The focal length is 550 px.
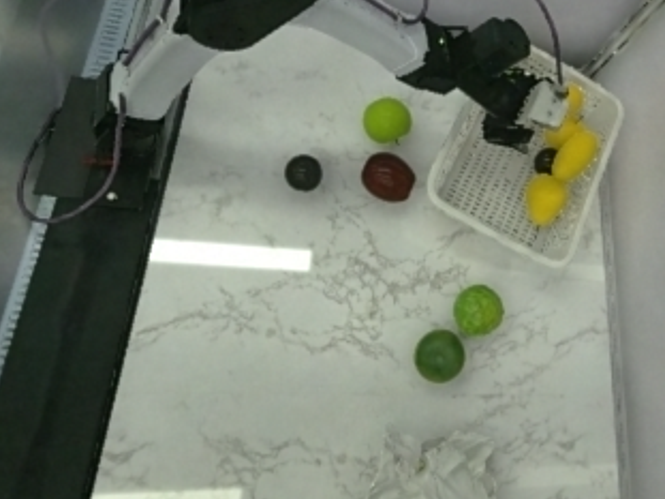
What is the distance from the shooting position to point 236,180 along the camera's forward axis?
88.9 cm

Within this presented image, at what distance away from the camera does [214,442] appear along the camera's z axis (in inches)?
31.87

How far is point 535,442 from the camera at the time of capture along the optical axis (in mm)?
816

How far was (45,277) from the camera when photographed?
0.844m

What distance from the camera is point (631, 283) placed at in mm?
836

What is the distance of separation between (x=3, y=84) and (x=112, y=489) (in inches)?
22.05

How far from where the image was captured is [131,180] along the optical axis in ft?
2.837

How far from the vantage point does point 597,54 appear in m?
0.950

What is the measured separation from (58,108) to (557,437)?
34.06 inches

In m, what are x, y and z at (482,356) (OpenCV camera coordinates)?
(0.245, 0.162, 0.842)

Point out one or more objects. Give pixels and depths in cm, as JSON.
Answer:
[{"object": "white plastic basket", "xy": [445, 159], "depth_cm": 80.2}, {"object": "white plastic bag", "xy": [422, 495], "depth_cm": 67.7}]

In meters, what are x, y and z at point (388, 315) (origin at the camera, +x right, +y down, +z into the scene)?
(0.101, 0.094, 0.851)

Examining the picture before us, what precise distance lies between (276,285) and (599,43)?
0.734m

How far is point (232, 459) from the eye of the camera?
31.70 inches

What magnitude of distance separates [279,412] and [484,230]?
0.369 meters
